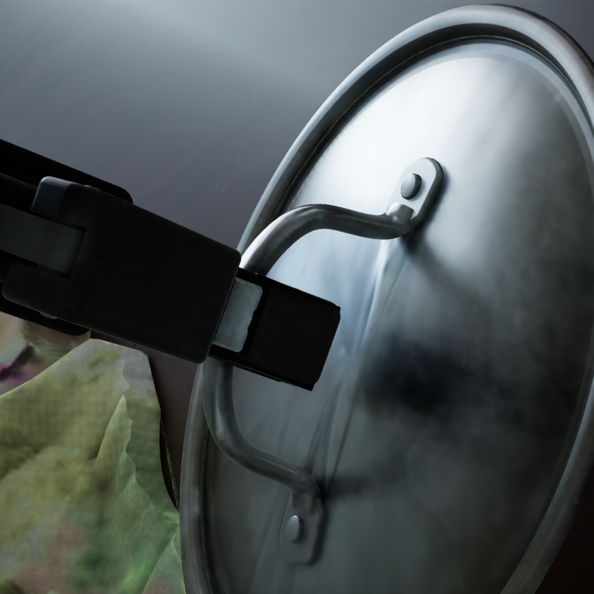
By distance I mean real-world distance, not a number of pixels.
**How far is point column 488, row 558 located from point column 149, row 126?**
423 millimeters

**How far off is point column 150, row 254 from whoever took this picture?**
427 millimeters

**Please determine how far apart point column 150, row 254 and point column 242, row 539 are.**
146 millimeters

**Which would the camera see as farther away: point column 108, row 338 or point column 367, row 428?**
point column 108, row 338

